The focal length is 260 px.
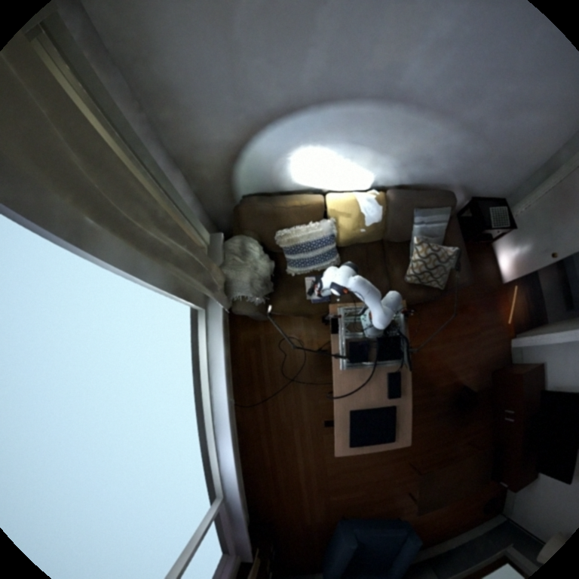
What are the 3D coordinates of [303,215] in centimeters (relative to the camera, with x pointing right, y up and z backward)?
(11.0, 57.8, -197.5)

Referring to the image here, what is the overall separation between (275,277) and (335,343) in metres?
0.791

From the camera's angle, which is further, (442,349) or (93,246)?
(442,349)

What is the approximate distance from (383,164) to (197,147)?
1.386 meters

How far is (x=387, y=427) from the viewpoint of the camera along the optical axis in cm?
163.0

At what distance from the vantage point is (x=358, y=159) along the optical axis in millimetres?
1724

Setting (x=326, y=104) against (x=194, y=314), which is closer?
(x=326, y=104)

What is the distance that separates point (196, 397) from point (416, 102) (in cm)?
248.3

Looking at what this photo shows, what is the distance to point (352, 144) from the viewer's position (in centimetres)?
156.0

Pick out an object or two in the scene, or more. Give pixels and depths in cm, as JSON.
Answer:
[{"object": "cushion", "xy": [349, 232], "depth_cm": 208.4}, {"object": "knitted blanket", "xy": [250, 262], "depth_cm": 191.8}, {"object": "white cloth", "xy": [375, 210], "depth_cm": 195.3}]

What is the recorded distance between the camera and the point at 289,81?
1.036 metres

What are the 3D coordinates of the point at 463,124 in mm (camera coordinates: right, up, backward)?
(1233, 1169, -1275)

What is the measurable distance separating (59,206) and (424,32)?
5.475ft

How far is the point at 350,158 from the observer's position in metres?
1.713

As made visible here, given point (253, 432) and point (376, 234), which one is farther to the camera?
point (253, 432)

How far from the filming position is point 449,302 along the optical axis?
8.404ft

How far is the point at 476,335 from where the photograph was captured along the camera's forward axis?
2455mm

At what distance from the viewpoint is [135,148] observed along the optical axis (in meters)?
0.874
